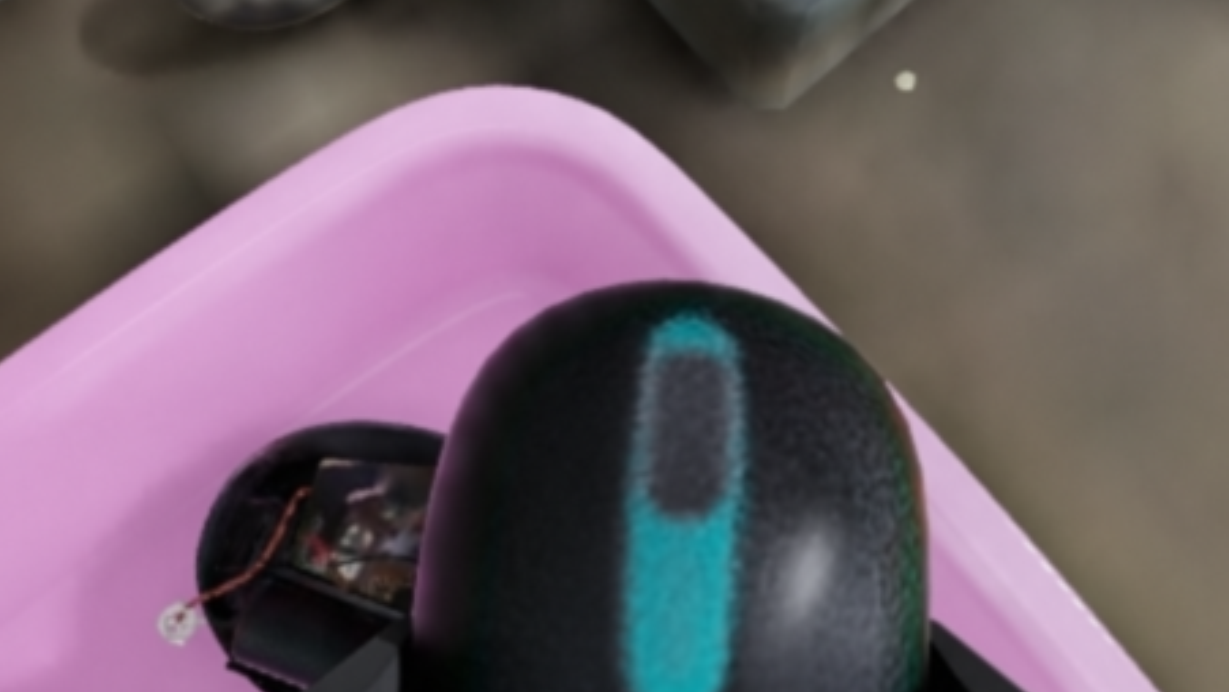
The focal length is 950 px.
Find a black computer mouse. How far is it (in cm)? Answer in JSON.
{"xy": [598, 578], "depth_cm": 8.4}
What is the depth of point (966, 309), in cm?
19.9
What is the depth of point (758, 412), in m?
0.091
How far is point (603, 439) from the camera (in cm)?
8.9
